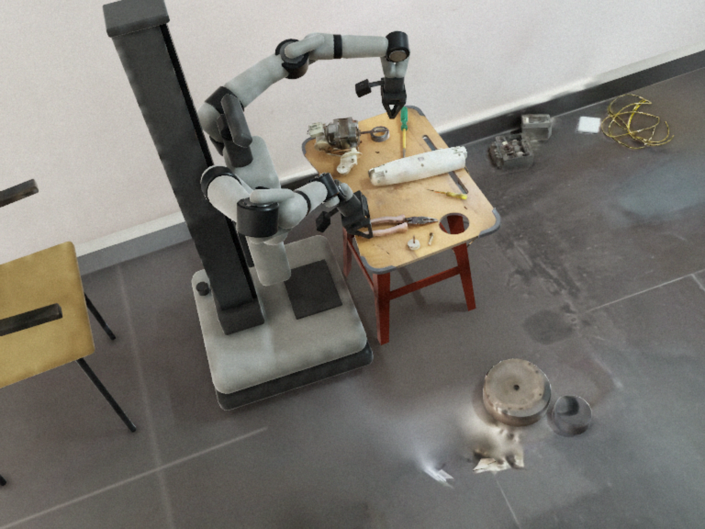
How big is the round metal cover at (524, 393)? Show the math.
True size ≈ 19.7 cm
Opposite edges: (482, 393), (551, 393)
Apparent size = 551 - 482 = 69 px
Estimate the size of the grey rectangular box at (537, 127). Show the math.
True size ≈ 11.7 cm
Opposite edges: (521, 127), (551, 127)
Apparent size = 551 - 521 = 30 px
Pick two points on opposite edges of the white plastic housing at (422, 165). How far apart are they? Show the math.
True size ≈ 28.4 cm
Opposite edges: (370, 179), (467, 154)
Apparent size = √((467 - 370)² + (179 - 154)²) = 100 px
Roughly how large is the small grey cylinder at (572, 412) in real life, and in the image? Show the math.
True size ≈ 11.1 cm
Opposite edges: (565, 433), (578, 396)
Apparent size = √((578 - 565)² + (433 - 396)²) = 39 px
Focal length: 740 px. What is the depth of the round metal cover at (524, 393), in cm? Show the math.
Depth = focal length × true size / apparent size = 740 × 19.7 / 69 = 211.3 cm
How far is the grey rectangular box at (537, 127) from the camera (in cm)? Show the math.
Depth = focal length × true size / apparent size = 740 × 11.7 / 30 = 288.6 cm
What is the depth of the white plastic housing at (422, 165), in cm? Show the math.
Depth = focal length × true size / apparent size = 740 × 28.4 / 100 = 210.2 cm
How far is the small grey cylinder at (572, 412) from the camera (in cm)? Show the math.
Depth = focal length × true size / apparent size = 740 × 11.1 / 39 = 210.6 cm
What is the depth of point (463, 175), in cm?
211.4
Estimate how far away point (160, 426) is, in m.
2.281
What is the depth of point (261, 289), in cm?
234.6
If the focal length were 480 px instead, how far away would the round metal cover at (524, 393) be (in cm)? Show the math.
Depth = focal length × true size / apparent size = 480 × 19.7 / 69 = 137.0 cm
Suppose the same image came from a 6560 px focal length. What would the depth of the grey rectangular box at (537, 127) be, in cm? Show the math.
Depth = focal length × true size / apparent size = 6560 × 11.7 / 30 = 2558.4 cm
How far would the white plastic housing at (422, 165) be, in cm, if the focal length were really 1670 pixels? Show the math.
Depth = focal length × true size / apparent size = 1670 × 28.4 / 100 = 474.3 cm
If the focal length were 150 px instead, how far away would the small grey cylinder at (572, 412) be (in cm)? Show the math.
Depth = focal length × true size / apparent size = 150 × 11.1 / 39 = 42.7 cm
